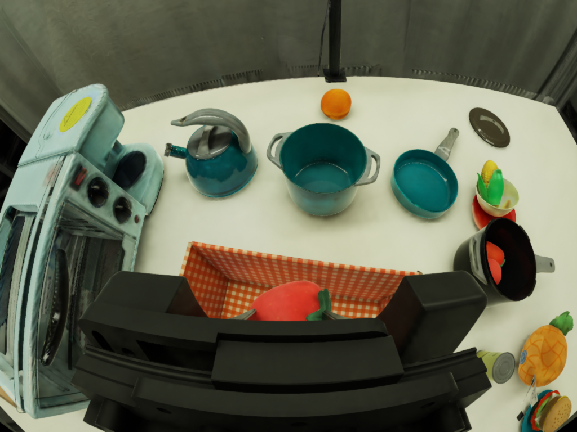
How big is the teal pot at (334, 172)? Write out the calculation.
Real span ≈ 12.4 cm
Opposite edges: (293, 131), (353, 198)
Span in pixels = sqrt((353 - 293)^2 + (198 - 131)^2) = 90 px
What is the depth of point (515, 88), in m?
0.96
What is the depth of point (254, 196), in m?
0.40
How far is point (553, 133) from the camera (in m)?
0.40
